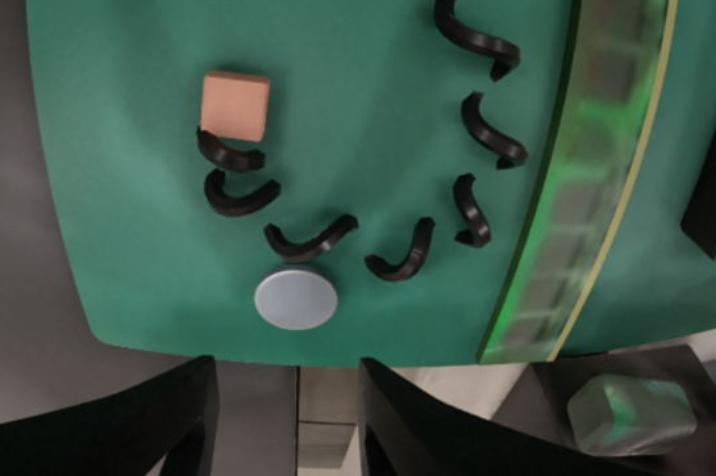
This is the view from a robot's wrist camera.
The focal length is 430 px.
Query: Estimate how far the coin battery sits to the left or right of the gripper tips. In cm, please. Number only. Count left as positive.
Result: -0.6
Query: How much reach is still needed along the approach axis to get level with the coin battery? In cm, please. Number only.
Result: 1.7
Query: How much does the wrist need to advance for the fingertips to be even with pixel <440, 275>? In cm, please. Number only.
Result: 1.9
Query: What's the approach-axis offset to pixel <179, 109> from the fingertips? In cm, please. Number only.
Result: 0.7
Query: I need the approach-axis distance from the fingertips to pixel <49, 145>. In cm, please. Number only.
Result: 0.9
Query: Move the end effector until it points at pixel <179, 109> — how far in each direction, sideways and vertical? In cm, please. Number only. Count left and up as positive.
Result: [+2.1, +5.7]
Query: Left or right of the claw is pixel <440, 275>?
Result: right
Query: How far across, left or right, is pixel <49, 145> from the jaws? In cm, please. Number only. Use signs: + is left.
Result: +5.4
